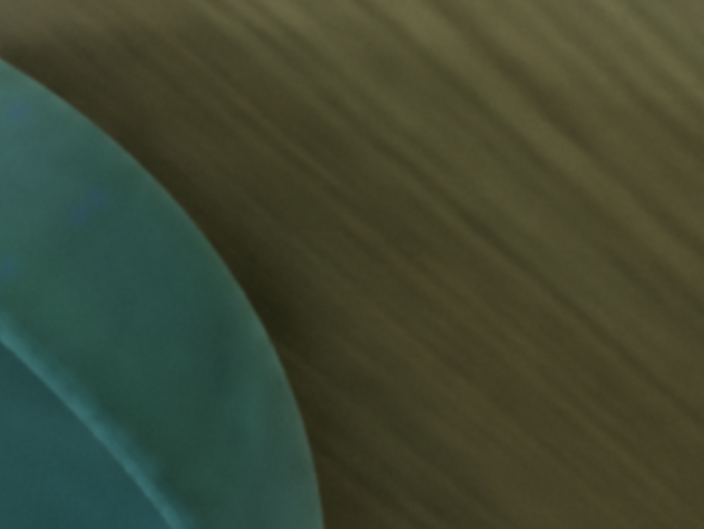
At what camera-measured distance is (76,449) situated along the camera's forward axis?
0.565ft

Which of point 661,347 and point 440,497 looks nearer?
point 661,347

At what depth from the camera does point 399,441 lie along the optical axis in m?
0.181

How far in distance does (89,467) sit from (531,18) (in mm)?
99

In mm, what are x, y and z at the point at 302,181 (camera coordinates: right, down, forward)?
(-8, -13, 162)

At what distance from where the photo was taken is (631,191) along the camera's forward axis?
15.0cm

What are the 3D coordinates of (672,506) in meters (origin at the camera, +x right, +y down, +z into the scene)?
(0.052, 0.039, 0.173)

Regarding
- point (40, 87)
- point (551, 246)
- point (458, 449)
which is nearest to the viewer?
point (40, 87)

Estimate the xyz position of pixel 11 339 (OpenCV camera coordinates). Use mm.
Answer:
(-27, 6, 84)

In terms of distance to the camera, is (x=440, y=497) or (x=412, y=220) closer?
(x=412, y=220)

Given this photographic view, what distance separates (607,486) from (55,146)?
10.8 cm

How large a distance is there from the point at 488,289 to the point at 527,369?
0.015 m

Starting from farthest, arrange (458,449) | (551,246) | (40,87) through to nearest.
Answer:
(458,449) > (551,246) > (40,87)

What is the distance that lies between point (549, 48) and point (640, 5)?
0.012m

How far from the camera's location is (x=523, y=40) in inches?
5.67

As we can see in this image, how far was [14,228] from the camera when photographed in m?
0.094

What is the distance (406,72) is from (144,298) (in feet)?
0.201

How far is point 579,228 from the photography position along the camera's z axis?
0.155m

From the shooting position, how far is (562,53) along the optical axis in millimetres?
144

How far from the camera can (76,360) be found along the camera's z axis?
8.7 cm

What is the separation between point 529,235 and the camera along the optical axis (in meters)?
0.157

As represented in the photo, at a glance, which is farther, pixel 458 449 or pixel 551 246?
pixel 458 449

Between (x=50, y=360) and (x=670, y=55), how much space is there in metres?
0.092
